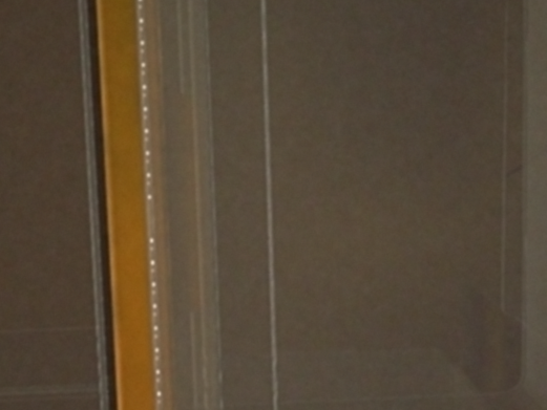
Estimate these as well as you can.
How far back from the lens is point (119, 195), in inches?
7.8 inches
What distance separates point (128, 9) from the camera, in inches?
7.6 inches
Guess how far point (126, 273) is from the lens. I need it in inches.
7.8 inches
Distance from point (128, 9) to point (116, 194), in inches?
1.3 inches
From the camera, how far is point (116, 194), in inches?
7.8 inches
